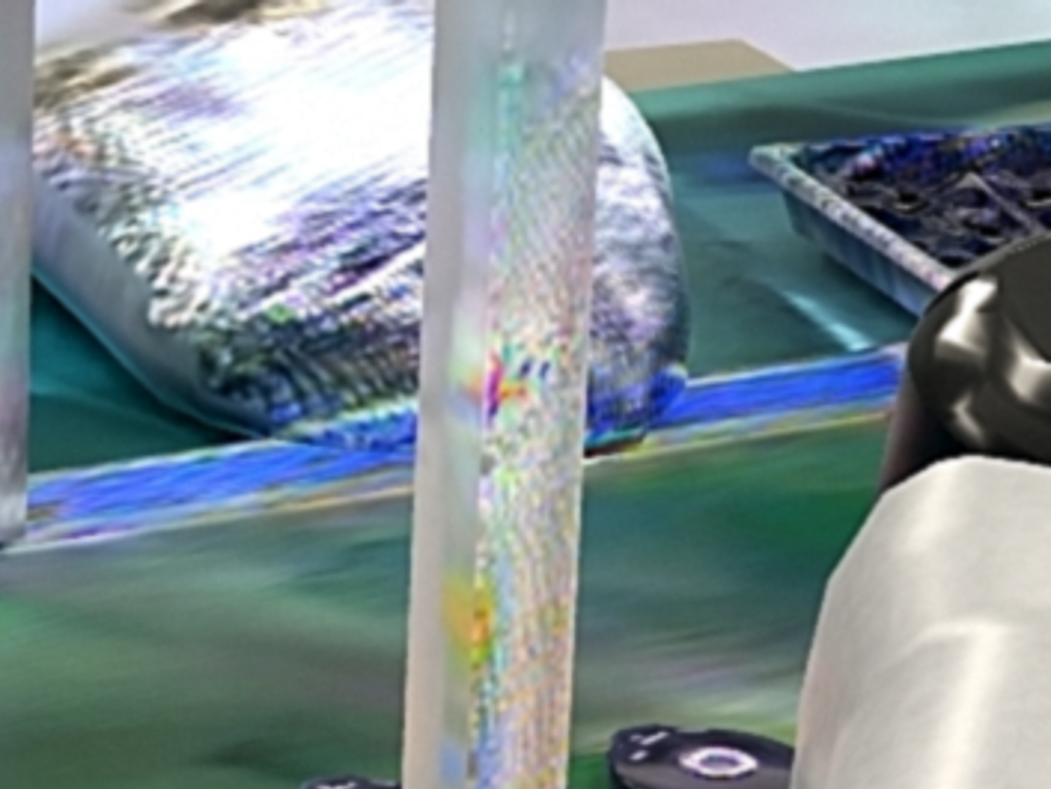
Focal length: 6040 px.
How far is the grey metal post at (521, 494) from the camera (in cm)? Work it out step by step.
Actual size: about 5.1 cm
Edges: (414, 489), (580, 498)
Size in pixels = sqrt((580 - 414)^2 + (498 - 489)^2) = 166 px
Distance = focal length * actual size / size in pixels = 6040 * 5.1 / 166 = 185.6 cm
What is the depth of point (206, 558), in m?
2.207
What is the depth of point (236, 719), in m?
2.059
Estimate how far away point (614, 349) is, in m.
2.319
